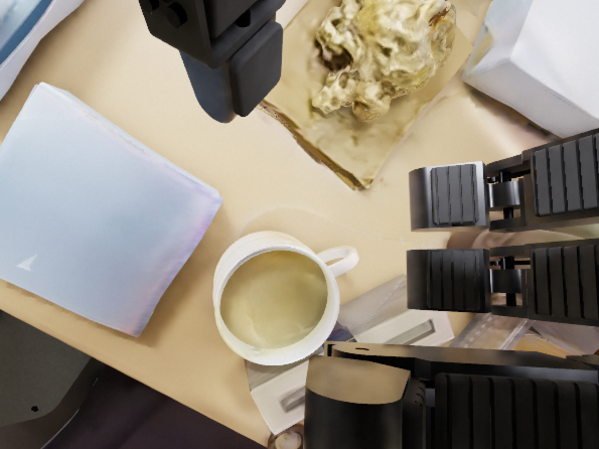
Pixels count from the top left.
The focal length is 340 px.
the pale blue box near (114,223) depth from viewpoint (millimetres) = 217
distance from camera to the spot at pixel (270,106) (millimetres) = 257
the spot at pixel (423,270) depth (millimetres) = 129
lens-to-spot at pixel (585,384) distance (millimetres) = 63
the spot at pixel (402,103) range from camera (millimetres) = 277
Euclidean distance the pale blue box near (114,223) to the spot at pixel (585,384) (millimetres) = 236
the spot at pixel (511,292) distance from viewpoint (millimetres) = 124
